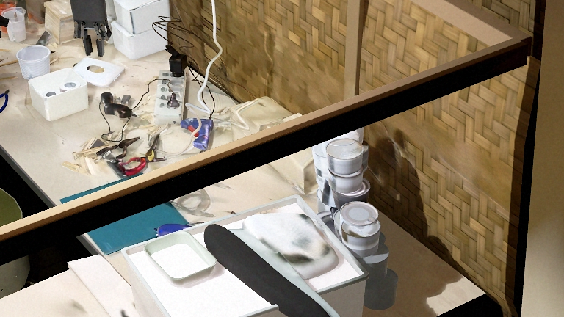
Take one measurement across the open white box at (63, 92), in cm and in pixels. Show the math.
True span ≈ 16.5 cm
Edges: (32, 102), (87, 85)
Span in the image = √((87 - 32)² + (102 - 85)²) = 58 px
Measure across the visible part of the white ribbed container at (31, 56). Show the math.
True span ≈ 8.6 cm
Edges: (19, 66), (49, 56)
Span in the image = √((49 - 19)² + (66 - 56)²) = 32 px
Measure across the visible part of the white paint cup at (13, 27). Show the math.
True span ≈ 10.3 cm
Edges: (13, 7), (14, 41)
Span in the image = √((14 - 13)² + (41 - 7)²) = 34 px
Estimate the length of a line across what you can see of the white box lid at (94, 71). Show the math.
True span ≈ 13.5 cm
Edges: (73, 66), (117, 77)
Span in the image = √((117 - 73)² + (77 - 66)²) = 45 px
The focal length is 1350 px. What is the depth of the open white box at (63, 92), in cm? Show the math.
Distance from the camera = focal length · true span / span in the image = 1350 · 16.5 / 58 = 384.1 cm
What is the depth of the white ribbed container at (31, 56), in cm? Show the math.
Distance from the camera = focal length · true span / span in the image = 1350 · 8.6 / 32 = 362.8 cm
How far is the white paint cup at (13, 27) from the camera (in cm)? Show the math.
Distance from the camera = focal length · true span / span in the image = 1350 · 10.3 / 34 = 409.0 cm
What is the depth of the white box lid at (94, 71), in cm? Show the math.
Distance from the camera = focal length · true span / span in the image = 1350 · 13.5 / 45 = 405.0 cm
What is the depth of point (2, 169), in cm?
480.9
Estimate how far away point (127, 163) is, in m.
3.42
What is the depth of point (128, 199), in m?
2.18
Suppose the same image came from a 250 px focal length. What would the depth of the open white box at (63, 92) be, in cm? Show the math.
Distance from the camera = focal length · true span / span in the image = 250 · 16.5 / 58 = 71.1 cm
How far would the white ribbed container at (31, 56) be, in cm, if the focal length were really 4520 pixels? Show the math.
Distance from the camera = focal length · true span / span in the image = 4520 · 8.6 / 32 = 1214.8 cm
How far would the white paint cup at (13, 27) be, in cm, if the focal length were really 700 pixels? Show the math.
Distance from the camera = focal length · true span / span in the image = 700 · 10.3 / 34 = 212.1 cm
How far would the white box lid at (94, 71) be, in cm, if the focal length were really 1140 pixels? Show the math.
Distance from the camera = focal length · true span / span in the image = 1140 · 13.5 / 45 = 342.0 cm
